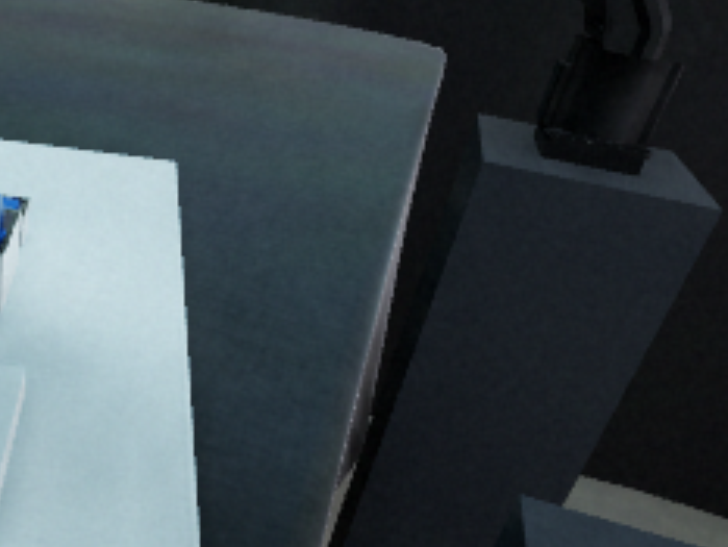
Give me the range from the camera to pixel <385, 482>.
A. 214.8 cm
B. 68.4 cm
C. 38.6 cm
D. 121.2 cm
B
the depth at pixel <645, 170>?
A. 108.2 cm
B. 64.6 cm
B
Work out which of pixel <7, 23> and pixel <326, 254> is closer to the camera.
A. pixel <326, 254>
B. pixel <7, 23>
A
